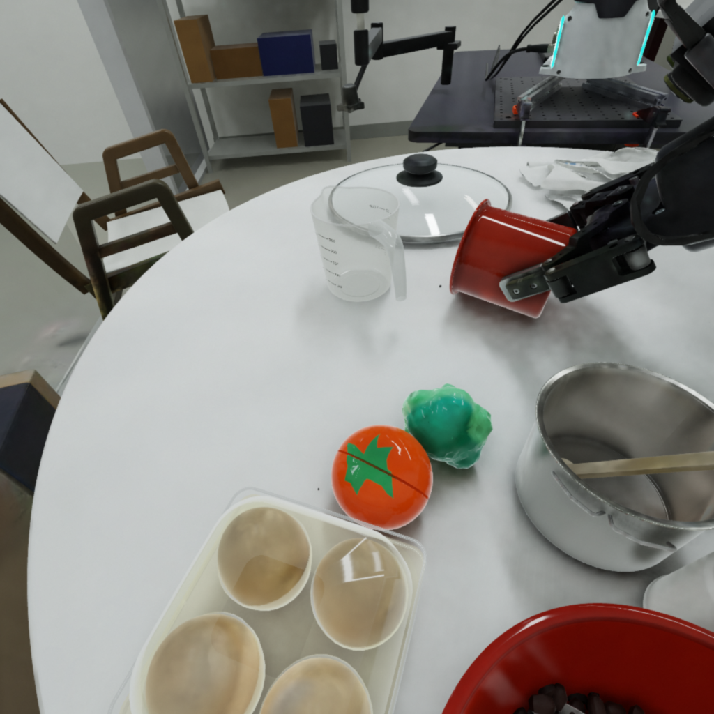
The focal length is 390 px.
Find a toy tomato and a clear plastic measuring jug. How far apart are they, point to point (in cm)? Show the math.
Toy tomato: at (365, 469), depth ≈ 21.3 cm
Clear plastic measuring jug: at (352, 246), depth ≈ 34.3 cm
Offset in the image plane ≈ 15.7 cm
Depth offset = 34.3 - 21.3 = 13.0 cm
Distance = √(offset in the image plane² + depth offset²) = √(15.7² + 13.0²) = 20.4 cm
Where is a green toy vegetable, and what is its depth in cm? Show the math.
Location: (432, 420)
Edges: (412, 391), (480, 454)
Apparent span = √((480 - 412)² + (454 - 391)²) = 93 px
Real span ≈ 5.7 cm
Depth = focal length · real span / apparent span = 390 · 5.7 / 93 = 23.9 cm
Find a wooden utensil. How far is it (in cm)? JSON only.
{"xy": [706, 459], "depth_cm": 18.8}
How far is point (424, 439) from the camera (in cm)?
23.8
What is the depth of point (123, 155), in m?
1.34
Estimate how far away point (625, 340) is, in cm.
33.7
